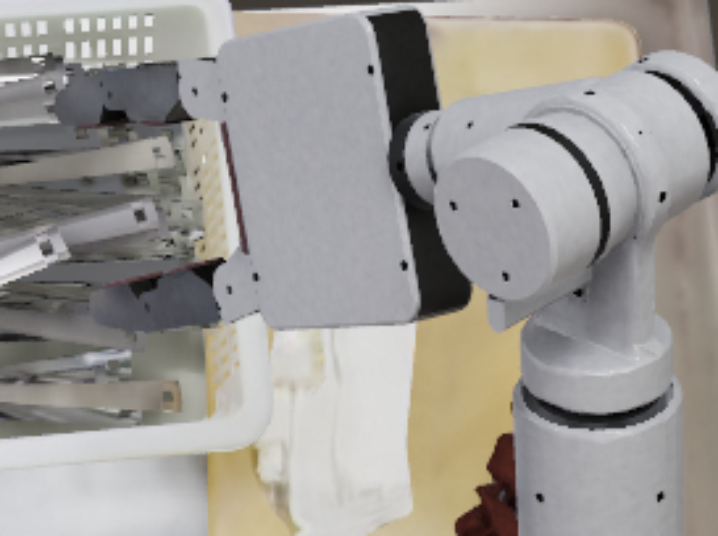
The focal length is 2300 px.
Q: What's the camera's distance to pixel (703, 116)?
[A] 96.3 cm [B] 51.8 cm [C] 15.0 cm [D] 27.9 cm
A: [A]
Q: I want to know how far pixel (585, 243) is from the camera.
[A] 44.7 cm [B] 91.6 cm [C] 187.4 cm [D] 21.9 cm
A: [B]
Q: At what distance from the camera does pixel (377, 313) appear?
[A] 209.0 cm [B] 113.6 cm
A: [B]
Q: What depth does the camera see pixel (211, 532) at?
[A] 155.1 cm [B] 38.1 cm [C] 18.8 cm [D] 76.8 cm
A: [A]
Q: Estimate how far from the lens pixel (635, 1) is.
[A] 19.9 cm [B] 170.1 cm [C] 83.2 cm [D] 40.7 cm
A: [B]
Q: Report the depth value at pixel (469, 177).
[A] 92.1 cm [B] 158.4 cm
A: [A]
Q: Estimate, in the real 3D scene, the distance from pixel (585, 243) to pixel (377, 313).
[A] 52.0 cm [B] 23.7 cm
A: [B]
